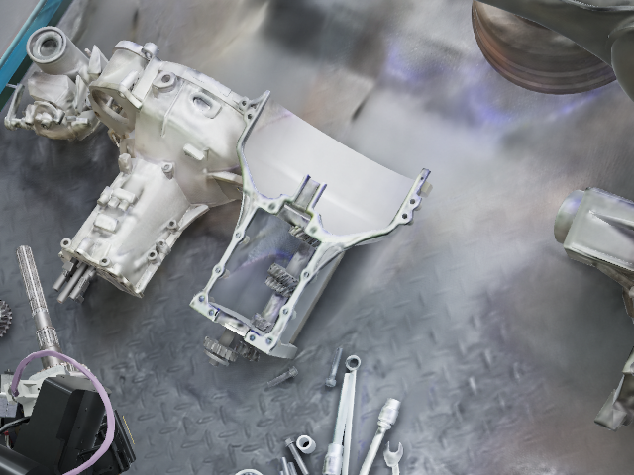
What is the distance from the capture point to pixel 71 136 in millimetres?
1723

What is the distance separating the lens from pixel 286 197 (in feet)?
4.856

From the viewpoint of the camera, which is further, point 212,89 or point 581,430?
point 212,89

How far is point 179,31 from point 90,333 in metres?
0.495

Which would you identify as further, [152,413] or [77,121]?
[77,121]

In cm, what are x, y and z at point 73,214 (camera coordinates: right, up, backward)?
(-36.6, 3.5, -173.3)

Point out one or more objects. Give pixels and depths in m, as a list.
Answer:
- open gearbox case (313, 173): 1.593 m
- long gear shaft (34, 297): 1.374 m
- chrome speed handle wrench (391, 413): 1.445 m
- short chrome extension bar (337, 458): 1.447 m

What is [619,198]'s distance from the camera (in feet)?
4.294

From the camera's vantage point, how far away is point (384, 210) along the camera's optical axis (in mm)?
1541

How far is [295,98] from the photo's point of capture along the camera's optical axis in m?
1.682

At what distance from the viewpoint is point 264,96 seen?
152.9 cm

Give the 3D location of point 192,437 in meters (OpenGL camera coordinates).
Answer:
(-0.166, -0.268, -1.540)

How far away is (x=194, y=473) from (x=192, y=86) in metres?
0.524

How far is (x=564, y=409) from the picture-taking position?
139.9 cm

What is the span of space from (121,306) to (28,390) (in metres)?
0.430

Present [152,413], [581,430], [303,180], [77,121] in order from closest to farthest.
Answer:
1. [581,430]
2. [303,180]
3. [152,413]
4. [77,121]

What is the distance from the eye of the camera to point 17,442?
1111 millimetres

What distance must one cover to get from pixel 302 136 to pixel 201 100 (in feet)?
0.482
